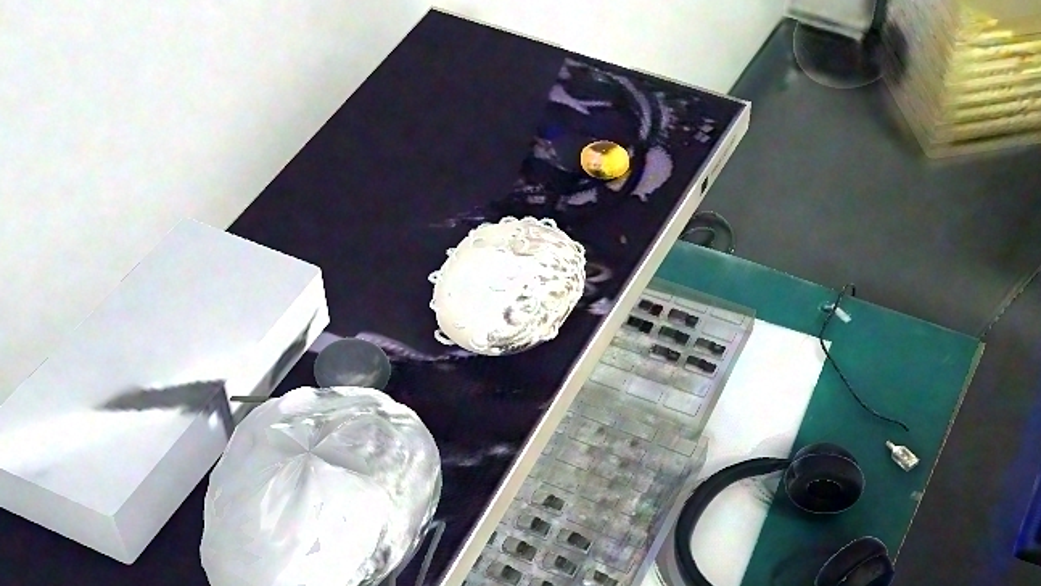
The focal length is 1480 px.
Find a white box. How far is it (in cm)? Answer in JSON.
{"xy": [158, 375], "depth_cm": 106.8}
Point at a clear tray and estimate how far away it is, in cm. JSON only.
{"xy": [645, 456], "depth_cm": 132.6}
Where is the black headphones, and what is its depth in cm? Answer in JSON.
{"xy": [837, 477], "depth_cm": 129.1}
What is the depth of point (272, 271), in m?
1.14
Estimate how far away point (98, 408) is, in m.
1.05
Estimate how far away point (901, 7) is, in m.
2.78
